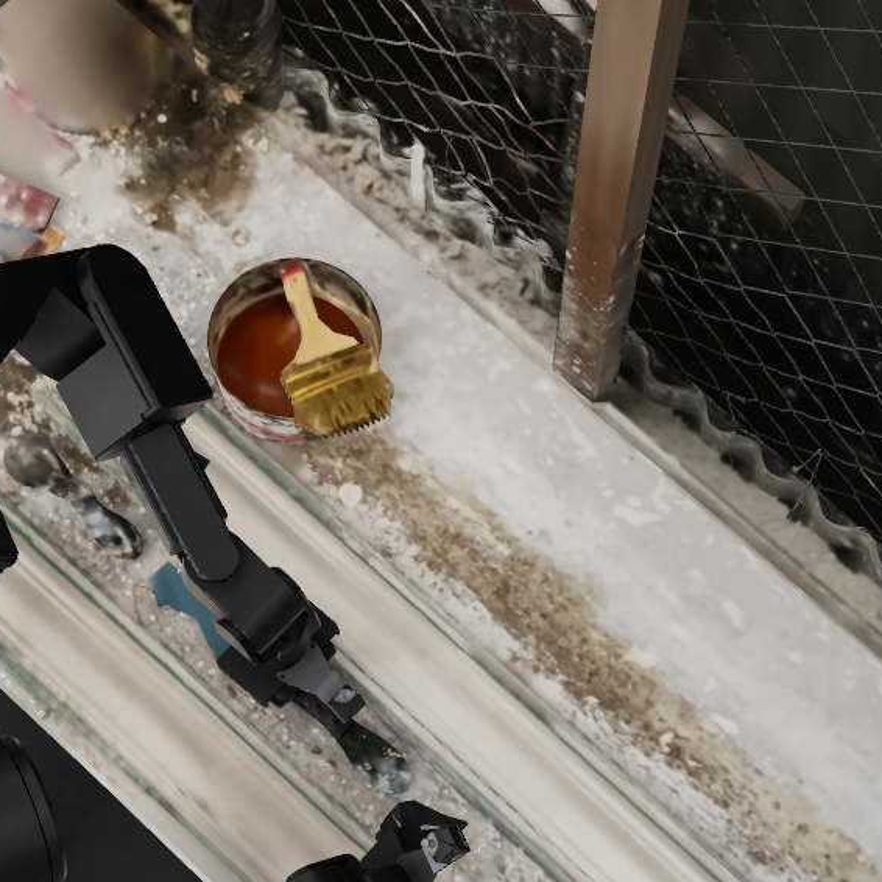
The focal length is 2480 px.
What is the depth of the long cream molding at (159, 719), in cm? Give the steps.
Actual size ≈ 8.1 cm
Edges: (130, 752), (189, 688)
Size in pixels = √((189 − 130)² + (752 − 688)²) = 87 px
Distance = focal length × actual size ÷ size in pixels = 2480 × 8.1 ÷ 87 = 230.9 cm
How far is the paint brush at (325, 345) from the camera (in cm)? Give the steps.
Actual size ≈ 17.4 cm
Edges: (303, 269), (352, 432)
Size in pixels = √((352 − 303)² + (432 − 269)²) = 170 px
Distance = focal length × actual size ÷ size in pixels = 2480 × 17.4 ÷ 170 = 253.8 cm
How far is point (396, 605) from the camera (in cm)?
240.2
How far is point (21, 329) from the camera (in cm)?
211.0
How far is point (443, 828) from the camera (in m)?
2.103
